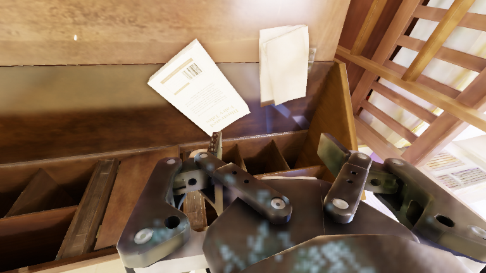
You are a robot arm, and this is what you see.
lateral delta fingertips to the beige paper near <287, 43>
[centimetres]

8 cm right.

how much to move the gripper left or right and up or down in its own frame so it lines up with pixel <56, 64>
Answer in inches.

14 in left, 2 in up.

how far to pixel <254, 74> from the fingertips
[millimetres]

297 mm.

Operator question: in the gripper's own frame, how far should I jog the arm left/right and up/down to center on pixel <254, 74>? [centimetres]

1 cm right, 2 cm up.

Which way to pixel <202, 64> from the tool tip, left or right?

Left.

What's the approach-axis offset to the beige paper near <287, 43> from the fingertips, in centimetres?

28 cm.

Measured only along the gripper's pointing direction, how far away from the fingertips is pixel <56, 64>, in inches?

8 in.

